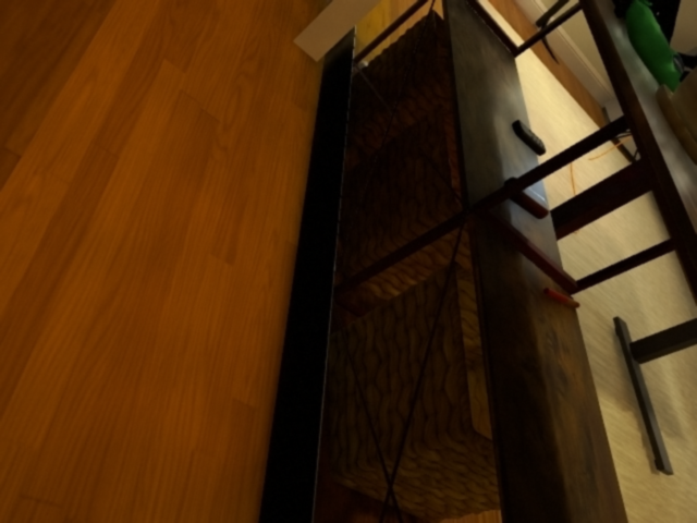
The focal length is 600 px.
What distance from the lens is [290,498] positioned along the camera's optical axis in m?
0.964

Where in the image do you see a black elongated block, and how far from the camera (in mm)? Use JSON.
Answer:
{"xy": [528, 138], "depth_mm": 1422}

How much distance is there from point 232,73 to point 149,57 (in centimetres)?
24.2

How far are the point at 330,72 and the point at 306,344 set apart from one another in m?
0.952

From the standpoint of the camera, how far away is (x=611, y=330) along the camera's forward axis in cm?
264.8

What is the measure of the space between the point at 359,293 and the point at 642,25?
0.758 meters

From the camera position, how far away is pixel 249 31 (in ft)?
5.485

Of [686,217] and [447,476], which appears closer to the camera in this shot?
[686,217]

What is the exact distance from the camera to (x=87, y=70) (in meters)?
1.190

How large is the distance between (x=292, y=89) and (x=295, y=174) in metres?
0.312

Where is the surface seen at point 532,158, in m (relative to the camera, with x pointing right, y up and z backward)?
(0.435, 0.244, -1.429)

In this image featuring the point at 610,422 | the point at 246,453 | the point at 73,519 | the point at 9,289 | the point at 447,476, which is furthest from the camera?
the point at 610,422

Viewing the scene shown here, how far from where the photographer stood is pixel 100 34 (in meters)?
1.259

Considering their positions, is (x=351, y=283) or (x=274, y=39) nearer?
(x=351, y=283)

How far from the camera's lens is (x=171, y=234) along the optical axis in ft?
3.793

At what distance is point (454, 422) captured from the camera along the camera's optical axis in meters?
0.881

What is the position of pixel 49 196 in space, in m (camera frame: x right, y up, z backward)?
(-0.500, 0.108, -1.008)

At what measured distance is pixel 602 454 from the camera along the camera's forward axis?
3.144 ft
